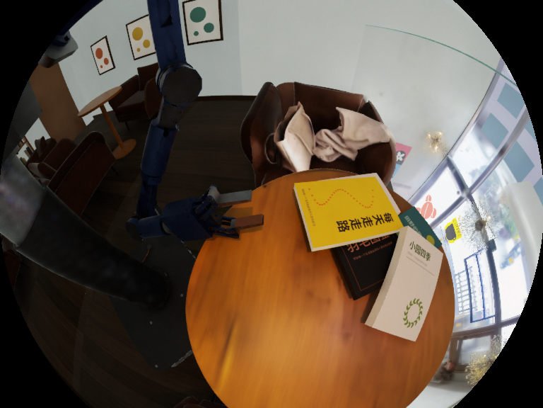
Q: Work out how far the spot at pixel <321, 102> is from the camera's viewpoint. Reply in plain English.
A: It's roughly 106.0 cm from the lens.
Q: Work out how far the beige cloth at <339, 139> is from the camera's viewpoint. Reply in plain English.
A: It's roughly 99.9 cm from the lens.
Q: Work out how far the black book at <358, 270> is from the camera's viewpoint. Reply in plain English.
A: It's roughly 32.4 cm from the lens.
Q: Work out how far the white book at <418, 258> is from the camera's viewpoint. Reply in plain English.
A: It's roughly 29.9 cm from the lens.
